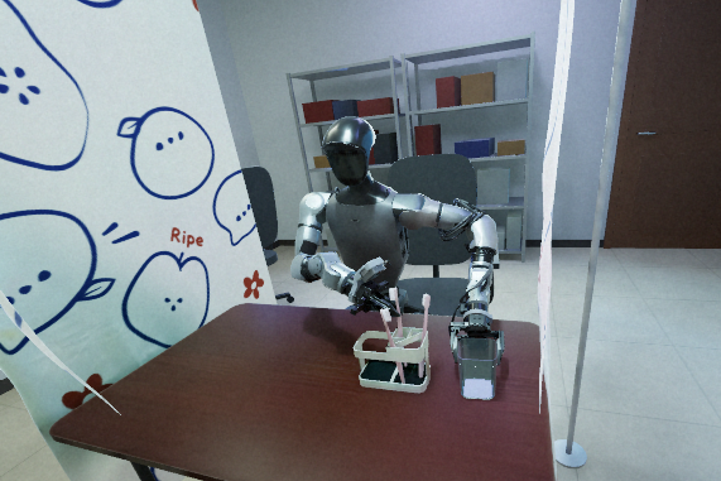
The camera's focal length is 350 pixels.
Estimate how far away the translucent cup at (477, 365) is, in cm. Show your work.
Real span ≈ 11.9 cm
Edge pixels: (477, 338), (477, 398)
Apparent span = 398 - 338 = 60 px
Depth = focal length × real span / apparent span = 350 × 11.9 / 60 = 69.4 cm
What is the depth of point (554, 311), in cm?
244.4
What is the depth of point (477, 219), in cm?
90.0
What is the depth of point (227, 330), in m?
1.079
